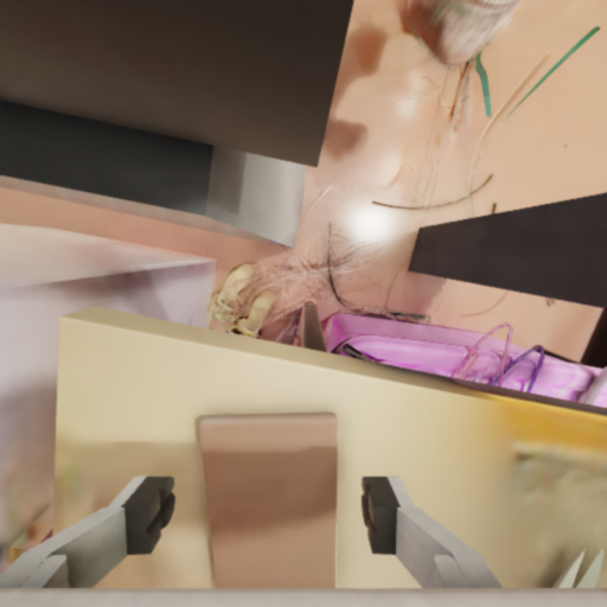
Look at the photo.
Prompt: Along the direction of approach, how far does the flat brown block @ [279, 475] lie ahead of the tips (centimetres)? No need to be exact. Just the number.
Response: 3

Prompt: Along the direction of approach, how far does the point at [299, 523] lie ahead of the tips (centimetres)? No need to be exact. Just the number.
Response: 3

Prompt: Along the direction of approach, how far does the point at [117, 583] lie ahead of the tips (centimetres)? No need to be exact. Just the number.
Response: 5

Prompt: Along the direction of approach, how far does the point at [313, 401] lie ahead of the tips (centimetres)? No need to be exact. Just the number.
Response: 3

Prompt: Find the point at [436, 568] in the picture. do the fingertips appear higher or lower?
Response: higher

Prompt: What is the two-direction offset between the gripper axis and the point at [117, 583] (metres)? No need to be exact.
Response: left 0.10, down 0.10

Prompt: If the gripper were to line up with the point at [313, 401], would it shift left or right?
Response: right

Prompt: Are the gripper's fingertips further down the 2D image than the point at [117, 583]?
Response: no

